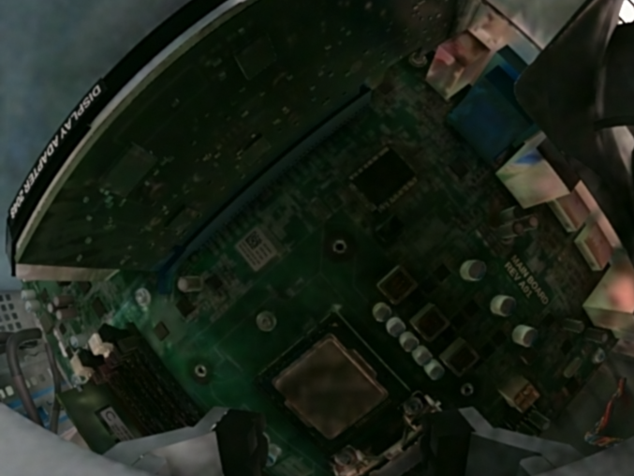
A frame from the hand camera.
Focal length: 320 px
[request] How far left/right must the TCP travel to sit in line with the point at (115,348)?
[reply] left by 9.0 centimetres
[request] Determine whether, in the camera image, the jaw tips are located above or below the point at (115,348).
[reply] below
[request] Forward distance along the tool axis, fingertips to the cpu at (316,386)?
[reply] 2.2 centimetres
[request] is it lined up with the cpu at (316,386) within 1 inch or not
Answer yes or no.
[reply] yes
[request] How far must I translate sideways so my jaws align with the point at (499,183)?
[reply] right by 6.2 centimetres
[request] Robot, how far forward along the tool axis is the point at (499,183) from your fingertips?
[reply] 2.9 centimetres
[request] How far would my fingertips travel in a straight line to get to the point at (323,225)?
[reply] 7.1 centimetres
